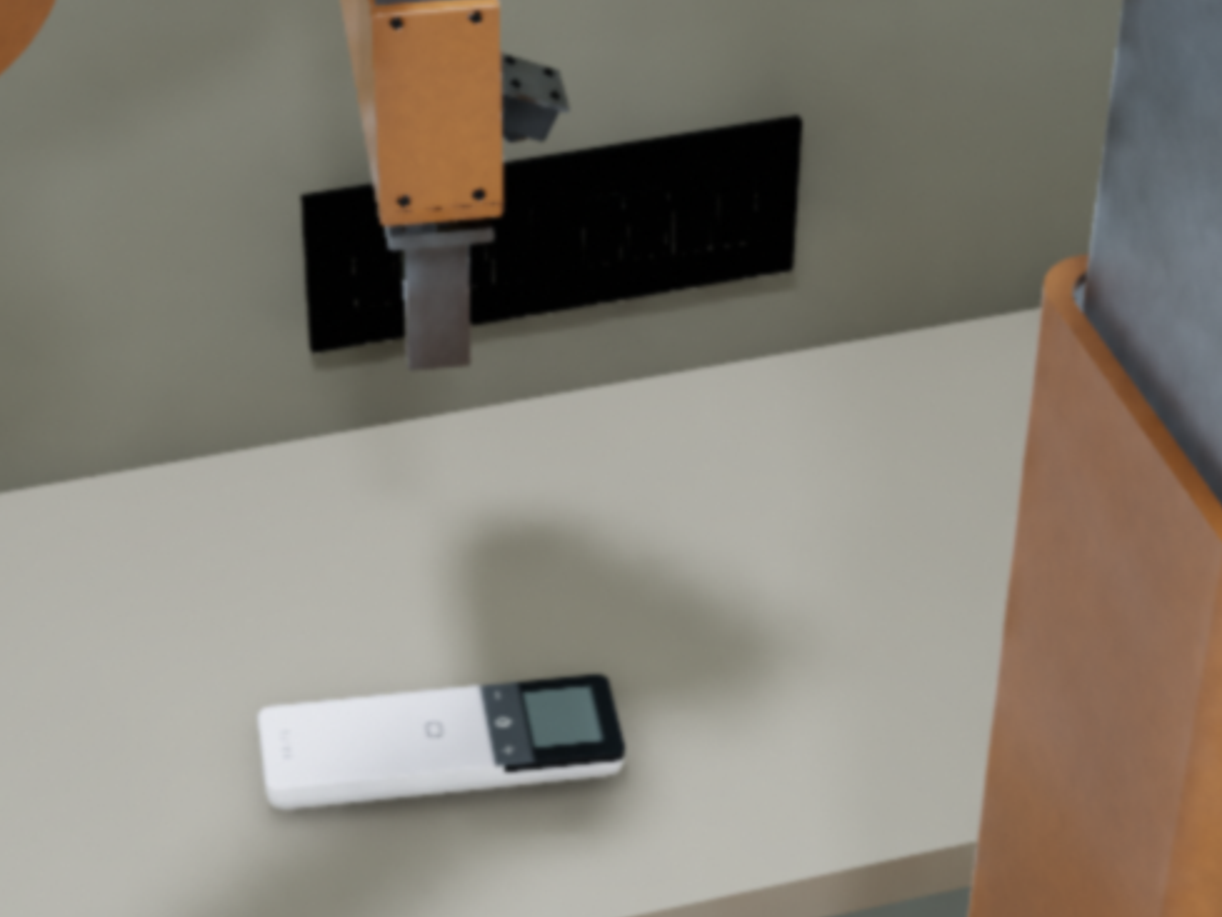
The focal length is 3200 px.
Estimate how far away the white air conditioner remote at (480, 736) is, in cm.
149.7
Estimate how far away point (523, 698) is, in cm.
152.1
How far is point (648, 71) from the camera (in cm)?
163.0
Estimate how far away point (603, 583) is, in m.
1.62
